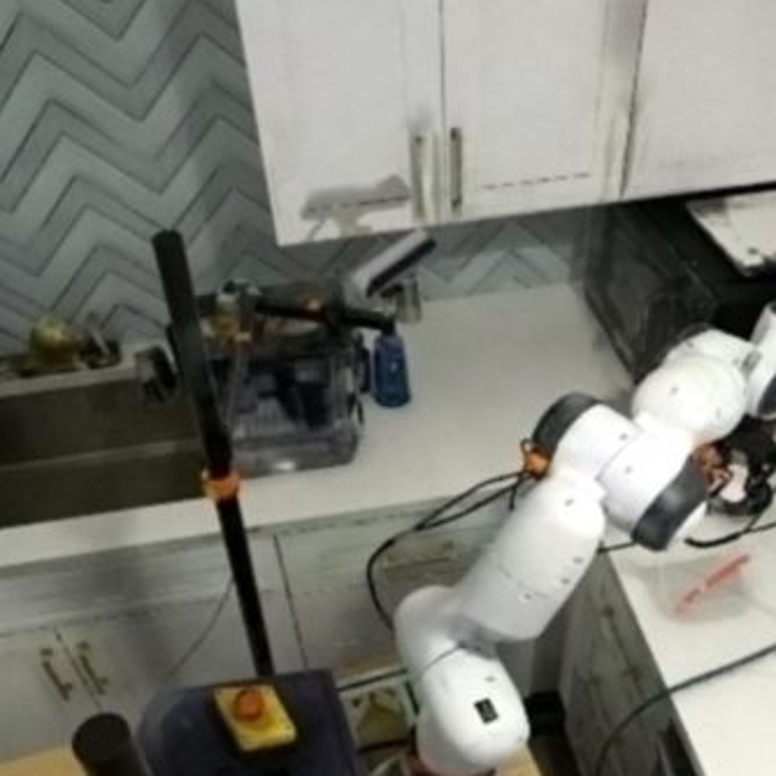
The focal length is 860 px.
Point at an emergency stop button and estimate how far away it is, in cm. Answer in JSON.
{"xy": [256, 709], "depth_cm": 117.9}
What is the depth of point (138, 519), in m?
1.59
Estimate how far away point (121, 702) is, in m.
1.90
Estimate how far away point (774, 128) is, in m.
1.54
